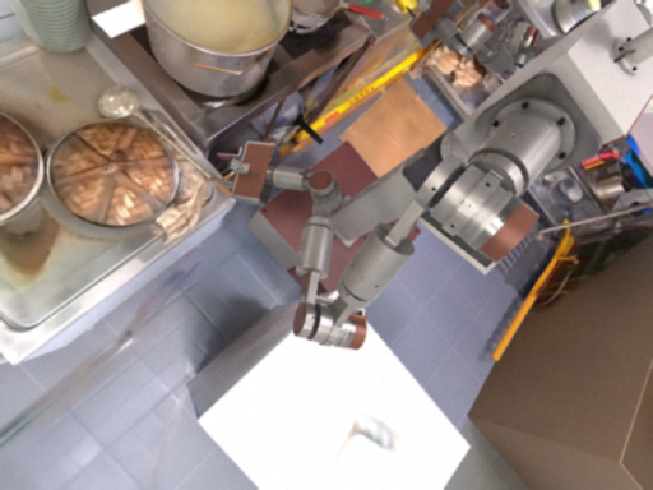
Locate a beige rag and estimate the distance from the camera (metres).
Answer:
(179, 215), 0.971 metres

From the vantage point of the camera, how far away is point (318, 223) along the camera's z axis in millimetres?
833

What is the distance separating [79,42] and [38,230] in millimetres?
505

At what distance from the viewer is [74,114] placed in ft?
3.129

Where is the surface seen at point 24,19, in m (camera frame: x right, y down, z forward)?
(-0.714, -0.533, 0.868)

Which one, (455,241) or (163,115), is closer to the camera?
(455,241)

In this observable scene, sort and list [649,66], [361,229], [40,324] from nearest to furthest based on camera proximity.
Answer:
[649,66] < [40,324] < [361,229]

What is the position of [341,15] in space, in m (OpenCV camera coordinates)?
(0.051, -0.793, 1.269)

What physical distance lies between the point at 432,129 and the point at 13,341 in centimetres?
232.5

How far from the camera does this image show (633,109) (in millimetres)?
613

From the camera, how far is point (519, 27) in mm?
1203

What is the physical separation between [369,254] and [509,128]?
0.308 metres

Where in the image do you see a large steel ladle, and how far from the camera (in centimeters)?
[116,95], 94.7 centimeters

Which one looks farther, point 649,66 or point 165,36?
point 165,36

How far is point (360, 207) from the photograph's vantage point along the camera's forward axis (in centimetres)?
138.1

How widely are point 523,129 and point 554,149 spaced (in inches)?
2.74

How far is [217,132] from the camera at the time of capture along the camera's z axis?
101.2cm

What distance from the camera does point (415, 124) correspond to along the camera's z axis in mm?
2351

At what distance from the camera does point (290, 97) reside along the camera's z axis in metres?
1.758
